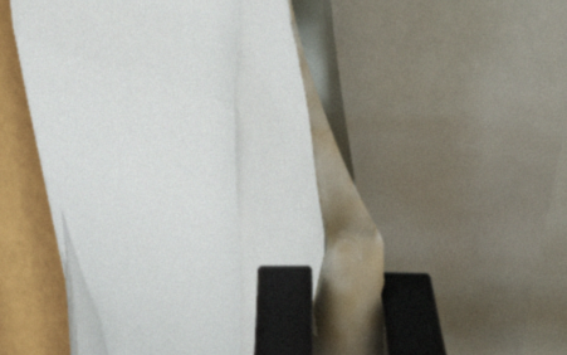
1. What distance is pixel (x=191, y=91) from the camera at in cm? Just the number.
22.5
2. From where this photo was taken, how far away is pixel (x=366, y=236) in cm? Just the number.
16.4
3. If I'm looking through this camera, how far away is pixel (x=456, y=180) in cm? Just the number.
24.9
4. Where along the depth axis is pixel (x=190, y=334), counting from the camera in cm? Just the number.
25.7
5. Range to pixel (x=527, y=185) in cm? Just the number.
24.7
6. Compute the depth of pixel (x=176, y=353) in camera coordinates. In cm, please. Just the number.
26.4
